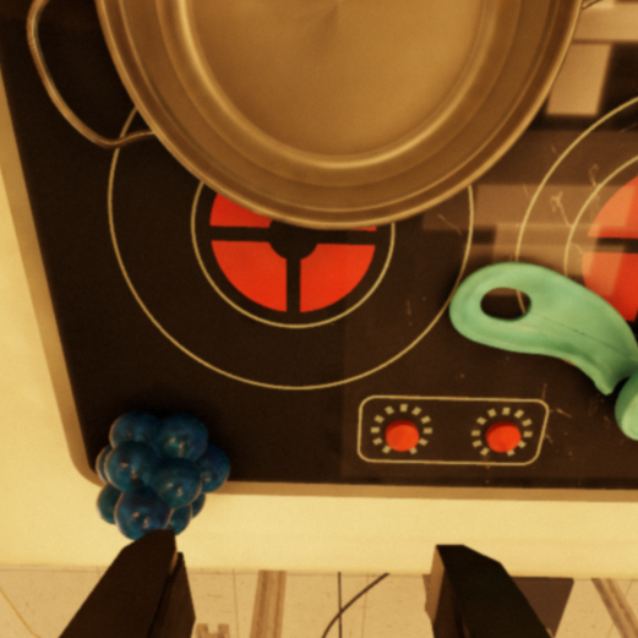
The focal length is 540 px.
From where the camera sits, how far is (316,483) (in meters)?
0.20

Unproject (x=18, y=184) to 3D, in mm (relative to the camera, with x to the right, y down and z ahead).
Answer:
(-86, -38, 158)

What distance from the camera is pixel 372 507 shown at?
0.703 feet

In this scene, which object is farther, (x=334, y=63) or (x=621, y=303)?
(x=621, y=303)

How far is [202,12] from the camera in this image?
13.9cm

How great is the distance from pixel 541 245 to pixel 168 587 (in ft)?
0.45

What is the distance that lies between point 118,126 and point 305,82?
0.05m

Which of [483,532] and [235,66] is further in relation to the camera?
[483,532]

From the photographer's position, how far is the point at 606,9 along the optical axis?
138 millimetres

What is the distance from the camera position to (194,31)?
0.14 m

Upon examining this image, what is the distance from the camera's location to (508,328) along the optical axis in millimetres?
171

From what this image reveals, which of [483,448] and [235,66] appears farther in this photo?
[483,448]

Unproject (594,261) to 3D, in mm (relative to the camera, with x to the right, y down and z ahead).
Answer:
(85, -18, 165)

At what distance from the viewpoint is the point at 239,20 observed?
0.14 meters

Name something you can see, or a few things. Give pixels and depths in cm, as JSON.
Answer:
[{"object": "blue grapes", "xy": [147, 487], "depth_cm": 17.4}]

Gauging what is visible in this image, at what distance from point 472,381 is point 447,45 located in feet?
0.34

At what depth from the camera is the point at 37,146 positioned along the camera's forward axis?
15.4cm

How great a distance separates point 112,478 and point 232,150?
0.354 feet
